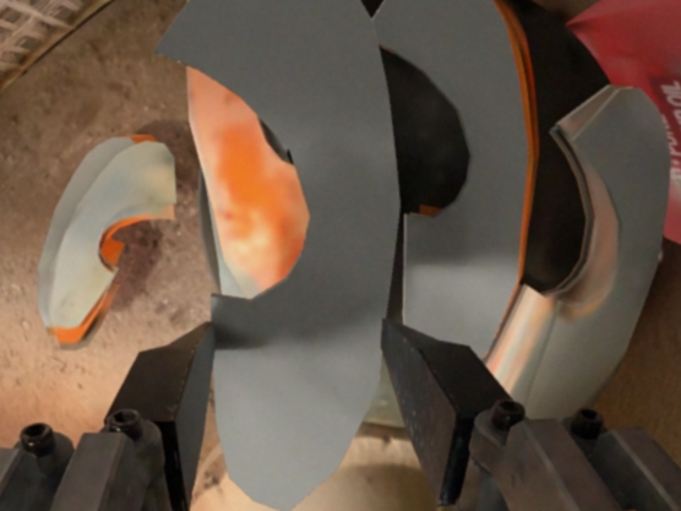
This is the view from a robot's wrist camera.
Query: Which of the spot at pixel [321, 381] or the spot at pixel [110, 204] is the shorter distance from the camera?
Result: The spot at pixel [321, 381].
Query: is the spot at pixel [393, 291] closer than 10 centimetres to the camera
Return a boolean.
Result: False
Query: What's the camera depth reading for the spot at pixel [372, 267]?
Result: About 13.0 centimetres.
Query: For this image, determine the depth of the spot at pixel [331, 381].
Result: About 13.7 centimetres.
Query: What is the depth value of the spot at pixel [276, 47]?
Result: About 11.5 centimetres.
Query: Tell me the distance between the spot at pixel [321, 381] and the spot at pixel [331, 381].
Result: About 0.3 centimetres.
